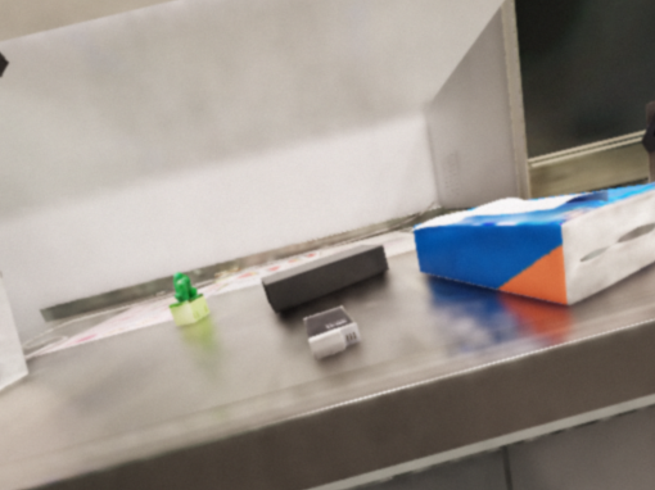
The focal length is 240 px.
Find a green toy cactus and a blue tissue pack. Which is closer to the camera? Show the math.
Green toy cactus: at (197, 304), depth: about 31.1 cm
Blue tissue pack: at (478, 252), depth: about 18.7 cm
Comparison: 18.7 < 31.1
Closer: blue tissue pack
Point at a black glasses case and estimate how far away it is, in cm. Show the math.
Location: (370, 259)
Endpoints: (267, 296), (386, 256)
Size in the image = sqrt((386 - 267)^2 + (296 - 256)^2) = 126 px
Physical size: about 15.4 cm
Depth = focal length * physical size / size in the image = 240 * 15.4 / 126 = 29.3 cm
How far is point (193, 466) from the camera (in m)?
0.11
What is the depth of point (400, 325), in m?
0.17
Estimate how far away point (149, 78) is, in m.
0.60
